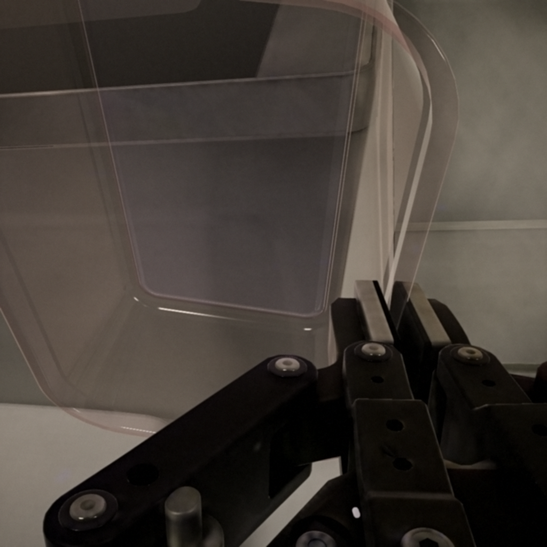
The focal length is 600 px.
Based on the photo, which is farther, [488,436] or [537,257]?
[537,257]

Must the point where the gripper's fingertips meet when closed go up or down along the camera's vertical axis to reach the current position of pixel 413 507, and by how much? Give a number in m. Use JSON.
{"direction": "down", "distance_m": 0.018}

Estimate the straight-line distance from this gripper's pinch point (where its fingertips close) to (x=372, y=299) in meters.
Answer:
0.019

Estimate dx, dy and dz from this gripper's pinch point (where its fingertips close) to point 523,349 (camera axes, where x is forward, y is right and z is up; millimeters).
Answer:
(305, 166, -49)

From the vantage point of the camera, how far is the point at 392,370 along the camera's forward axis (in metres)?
0.117

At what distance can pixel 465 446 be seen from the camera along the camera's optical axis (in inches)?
4.34

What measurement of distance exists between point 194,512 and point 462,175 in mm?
500

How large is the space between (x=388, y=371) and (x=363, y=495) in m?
0.038

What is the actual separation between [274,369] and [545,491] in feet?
0.169

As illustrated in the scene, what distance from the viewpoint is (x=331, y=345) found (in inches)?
5.88

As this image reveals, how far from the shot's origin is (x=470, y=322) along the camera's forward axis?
50.0cm

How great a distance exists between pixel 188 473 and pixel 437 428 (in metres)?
0.060

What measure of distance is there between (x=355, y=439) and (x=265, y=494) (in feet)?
0.085

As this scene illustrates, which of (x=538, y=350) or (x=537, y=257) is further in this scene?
(x=537, y=257)

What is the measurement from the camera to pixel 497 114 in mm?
488

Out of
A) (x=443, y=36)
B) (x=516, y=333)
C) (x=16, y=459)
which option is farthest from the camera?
(x=516, y=333)

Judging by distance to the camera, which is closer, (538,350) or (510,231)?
(538,350)

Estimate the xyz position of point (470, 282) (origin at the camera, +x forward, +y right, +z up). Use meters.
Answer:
(0.530, 0.173, -0.008)

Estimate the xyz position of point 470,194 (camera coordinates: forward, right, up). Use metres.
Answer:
(0.550, 0.179, 0.072)

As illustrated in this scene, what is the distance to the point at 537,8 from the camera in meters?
0.424

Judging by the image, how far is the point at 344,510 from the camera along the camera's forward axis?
0.283 ft

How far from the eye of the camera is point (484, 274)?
0.533m

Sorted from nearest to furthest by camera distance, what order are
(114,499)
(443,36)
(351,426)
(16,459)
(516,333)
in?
1. (114,499)
2. (351,426)
3. (16,459)
4. (443,36)
5. (516,333)

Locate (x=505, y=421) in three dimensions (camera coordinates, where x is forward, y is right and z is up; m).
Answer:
(0.096, 0.037, -0.024)

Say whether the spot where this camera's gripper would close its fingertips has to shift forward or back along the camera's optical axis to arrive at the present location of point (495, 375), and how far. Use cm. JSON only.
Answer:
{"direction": "back", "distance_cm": 5.2}

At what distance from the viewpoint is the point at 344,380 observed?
0.119 m

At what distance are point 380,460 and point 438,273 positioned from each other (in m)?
0.477
